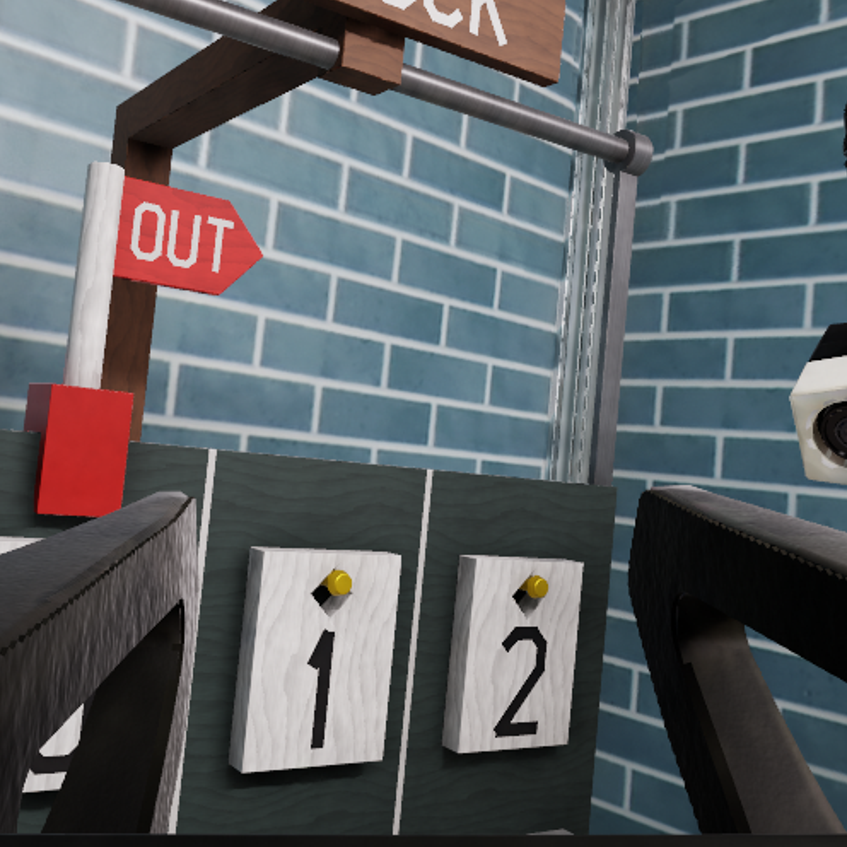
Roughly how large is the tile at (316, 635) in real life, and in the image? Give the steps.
Actual span ≈ 6.8 cm
Endpoints: (304, 766), (325, 549)
Span in pixels = √((325 − 304)² + (766 − 549)²) = 218 px
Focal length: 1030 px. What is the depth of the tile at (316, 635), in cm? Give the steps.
Distance = focal length × actual span / span in pixels = 1030 × 6.8 / 218 = 32.1 cm
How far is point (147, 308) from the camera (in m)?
0.516
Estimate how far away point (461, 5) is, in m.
0.352
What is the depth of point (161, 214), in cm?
31.1
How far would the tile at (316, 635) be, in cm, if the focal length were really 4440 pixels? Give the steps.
Distance = focal length × actual span / span in pixels = 4440 × 6.8 / 218 = 138.5 cm
